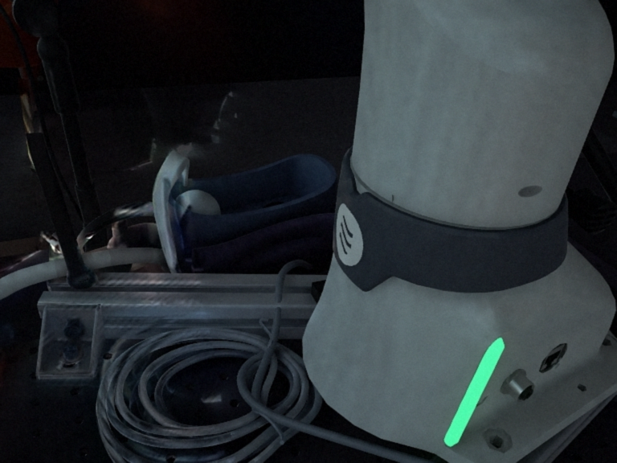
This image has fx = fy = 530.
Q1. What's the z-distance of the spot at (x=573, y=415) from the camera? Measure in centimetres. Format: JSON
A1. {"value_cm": 31.9}

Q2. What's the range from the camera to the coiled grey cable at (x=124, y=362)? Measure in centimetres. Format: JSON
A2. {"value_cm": 37.9}

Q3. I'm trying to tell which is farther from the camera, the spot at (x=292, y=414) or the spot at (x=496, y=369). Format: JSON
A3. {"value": "spot at (x=292, y=414)"}

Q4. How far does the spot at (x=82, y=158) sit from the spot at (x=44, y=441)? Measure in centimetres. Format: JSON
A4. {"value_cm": 26.2}

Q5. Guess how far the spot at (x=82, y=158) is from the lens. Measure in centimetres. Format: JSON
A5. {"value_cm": 49.9}

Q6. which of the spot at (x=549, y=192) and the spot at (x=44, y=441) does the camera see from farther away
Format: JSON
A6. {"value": "spot at (x=44, y=441)"}

